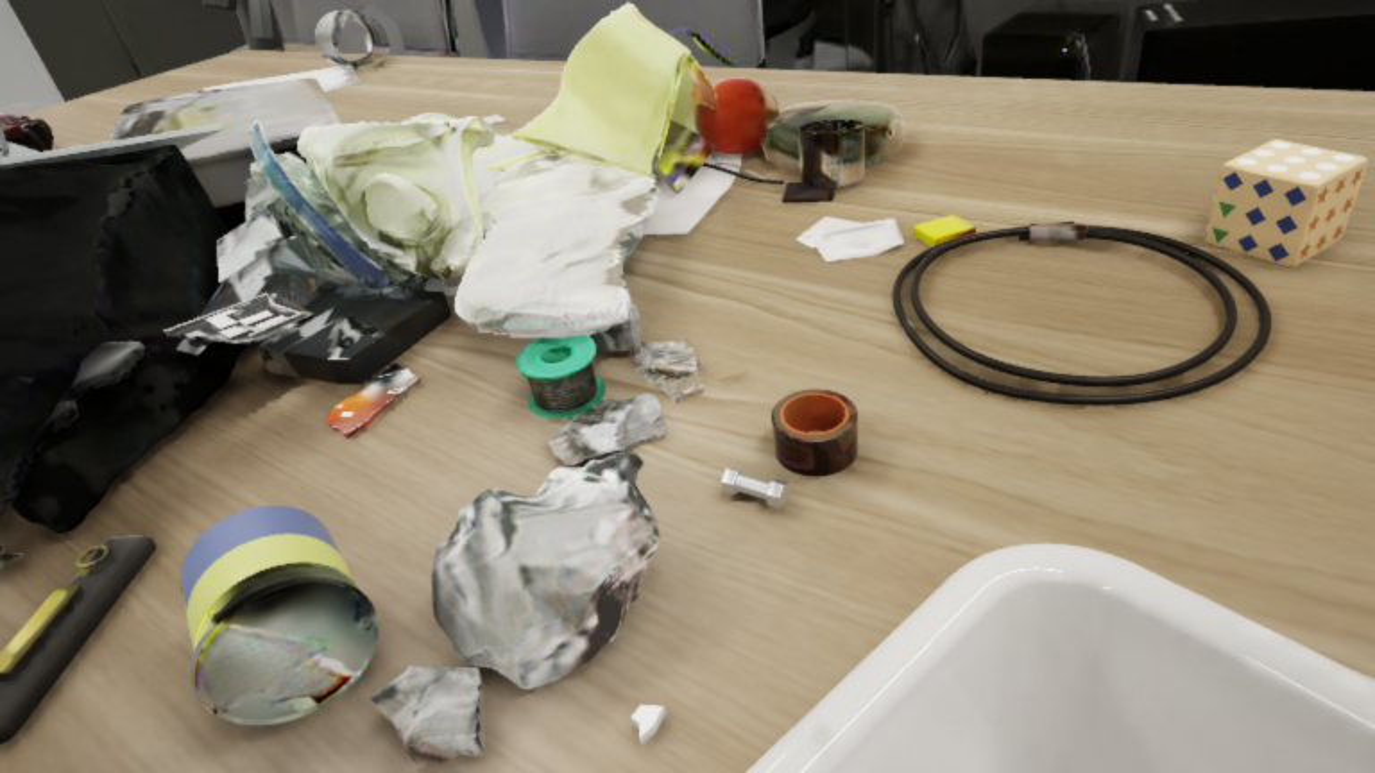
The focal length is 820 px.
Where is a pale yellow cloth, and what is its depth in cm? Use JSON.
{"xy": [632, 104], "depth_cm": 70.6}
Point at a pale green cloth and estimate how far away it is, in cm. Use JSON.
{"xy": [391, 204], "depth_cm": 56.1}
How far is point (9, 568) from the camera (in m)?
0.442
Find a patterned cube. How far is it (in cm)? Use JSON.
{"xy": [1289, 201], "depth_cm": 49.8}
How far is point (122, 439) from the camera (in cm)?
48.8
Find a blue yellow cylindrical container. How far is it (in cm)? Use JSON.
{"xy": [298, 646], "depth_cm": 32.6}
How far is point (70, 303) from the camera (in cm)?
47.8
